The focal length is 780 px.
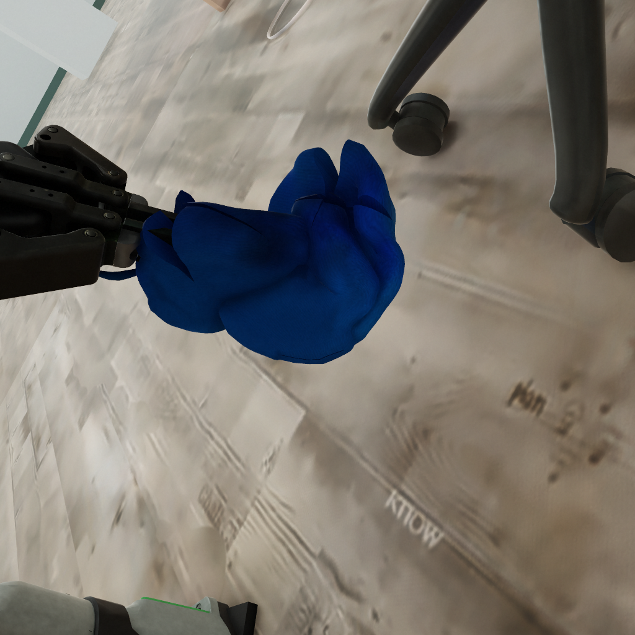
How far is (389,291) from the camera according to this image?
1.305 feet

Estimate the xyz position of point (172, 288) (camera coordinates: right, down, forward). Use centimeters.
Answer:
(-7.8, -1.6, 42.2)

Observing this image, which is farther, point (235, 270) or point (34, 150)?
point (34, 150)

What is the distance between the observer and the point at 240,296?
1.413 ft

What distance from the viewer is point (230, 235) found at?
1.270 ft

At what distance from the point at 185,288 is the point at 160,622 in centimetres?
46.1

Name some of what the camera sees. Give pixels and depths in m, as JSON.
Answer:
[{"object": "black office chair", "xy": [598, 194], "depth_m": 0.551}, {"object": "blue cloth", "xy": [335, 250], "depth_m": 0.402}]

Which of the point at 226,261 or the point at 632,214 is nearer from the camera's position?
the point at 226,261

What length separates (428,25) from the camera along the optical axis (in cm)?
79.1

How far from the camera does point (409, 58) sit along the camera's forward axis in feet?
2.699

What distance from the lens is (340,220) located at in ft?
1.340

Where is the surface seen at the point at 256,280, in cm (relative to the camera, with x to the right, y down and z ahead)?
(-3.3, -2.0, 41.8)

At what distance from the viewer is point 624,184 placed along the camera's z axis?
1.857 feet

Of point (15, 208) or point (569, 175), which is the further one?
point (569, 175)

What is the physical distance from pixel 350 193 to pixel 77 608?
19.56 inches

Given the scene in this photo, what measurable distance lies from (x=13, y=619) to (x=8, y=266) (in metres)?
0.425

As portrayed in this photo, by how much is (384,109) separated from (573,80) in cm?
34.6

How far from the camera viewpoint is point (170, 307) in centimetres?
43.1
